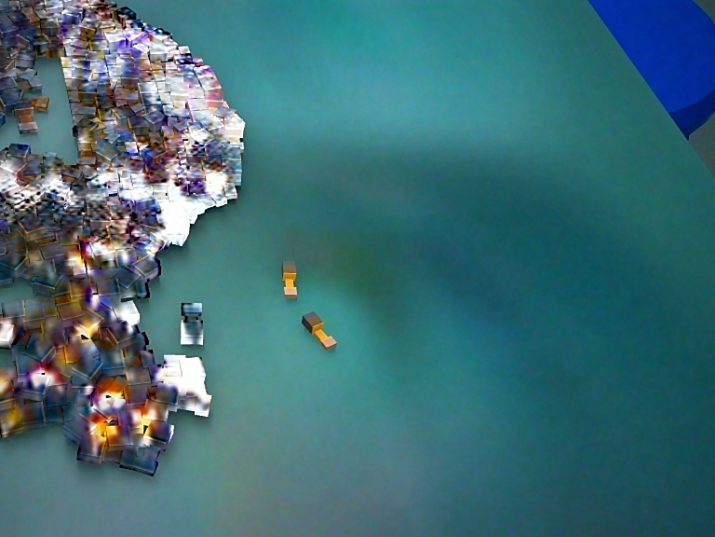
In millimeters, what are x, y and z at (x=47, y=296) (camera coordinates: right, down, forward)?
(-121, 11, 490)

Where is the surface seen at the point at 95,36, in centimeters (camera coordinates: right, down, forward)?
(-12.8, -11.3, 61.5)

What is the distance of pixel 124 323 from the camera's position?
0.478m

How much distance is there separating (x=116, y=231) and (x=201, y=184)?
4.7 centimetres

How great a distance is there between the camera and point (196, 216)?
1.754 feet

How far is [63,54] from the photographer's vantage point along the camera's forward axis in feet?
1.988

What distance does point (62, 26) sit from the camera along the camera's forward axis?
62.0 cm

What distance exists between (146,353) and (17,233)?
0.277 feet

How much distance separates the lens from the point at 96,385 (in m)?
0.464

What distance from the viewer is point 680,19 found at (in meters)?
1.280

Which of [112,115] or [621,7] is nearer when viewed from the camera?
[112,115]

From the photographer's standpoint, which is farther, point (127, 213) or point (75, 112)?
point (75, 112)

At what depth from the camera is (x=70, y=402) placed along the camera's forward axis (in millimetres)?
454

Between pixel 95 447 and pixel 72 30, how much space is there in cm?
25.6

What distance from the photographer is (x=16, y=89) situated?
0.576m

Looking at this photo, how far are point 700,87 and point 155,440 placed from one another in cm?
87.8

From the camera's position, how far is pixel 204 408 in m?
0.460

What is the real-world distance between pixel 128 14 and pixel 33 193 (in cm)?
14.2

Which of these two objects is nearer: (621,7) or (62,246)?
(62,246)

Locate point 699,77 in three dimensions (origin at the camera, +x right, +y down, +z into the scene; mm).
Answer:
(323, -180, 1209)

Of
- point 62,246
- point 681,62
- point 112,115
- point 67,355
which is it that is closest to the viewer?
point 67,355

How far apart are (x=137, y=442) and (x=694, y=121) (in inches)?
33.52

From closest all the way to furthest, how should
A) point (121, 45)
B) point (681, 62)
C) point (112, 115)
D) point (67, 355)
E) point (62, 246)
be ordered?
point (67, 355) → point (62, 246) → point (112, 115) → point (121, 45) → point (681, 62)
